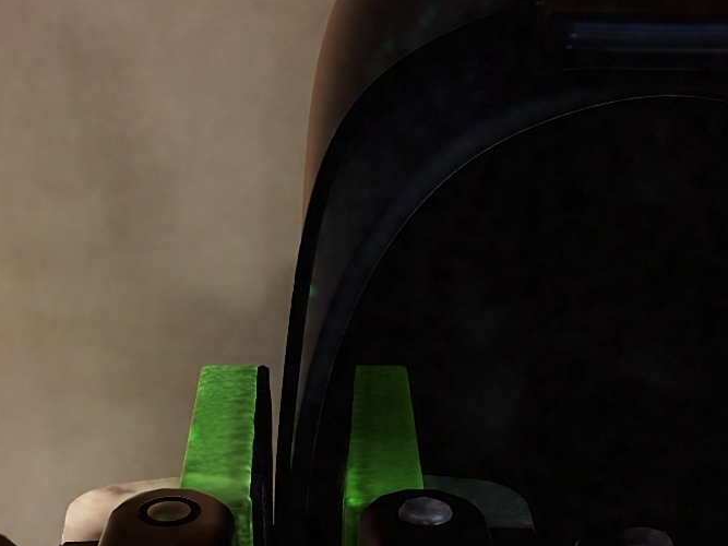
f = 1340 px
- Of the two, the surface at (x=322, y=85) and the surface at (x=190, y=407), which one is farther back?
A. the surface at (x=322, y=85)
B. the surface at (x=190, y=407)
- B
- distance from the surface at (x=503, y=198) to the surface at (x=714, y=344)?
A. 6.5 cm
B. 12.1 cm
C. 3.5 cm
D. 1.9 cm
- C
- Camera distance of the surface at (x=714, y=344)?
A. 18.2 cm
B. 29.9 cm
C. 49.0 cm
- A
